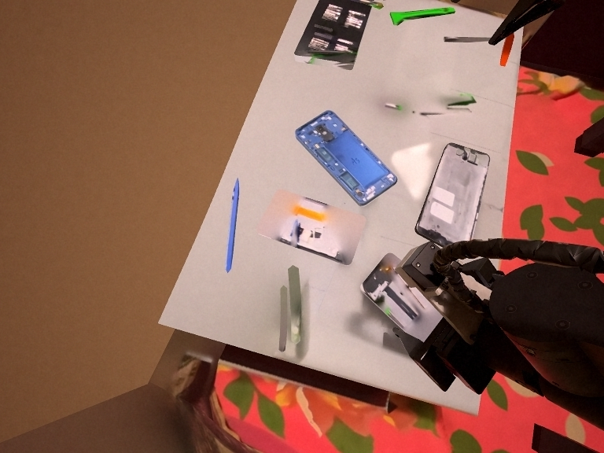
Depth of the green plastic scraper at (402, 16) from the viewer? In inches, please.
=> About 21.6 inches
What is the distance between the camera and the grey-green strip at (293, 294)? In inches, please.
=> About 15.5 inches
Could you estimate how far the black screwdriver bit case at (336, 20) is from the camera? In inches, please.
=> About 21.2 inches
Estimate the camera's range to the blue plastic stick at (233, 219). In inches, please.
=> About 17.4 inches
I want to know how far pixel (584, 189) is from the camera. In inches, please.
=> About 24.9 inches
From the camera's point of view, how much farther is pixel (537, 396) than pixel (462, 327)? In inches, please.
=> About 10.1 inches
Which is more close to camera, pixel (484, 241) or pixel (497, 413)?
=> Pixel (484, 241)
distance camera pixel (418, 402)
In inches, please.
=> About 20.5 inches
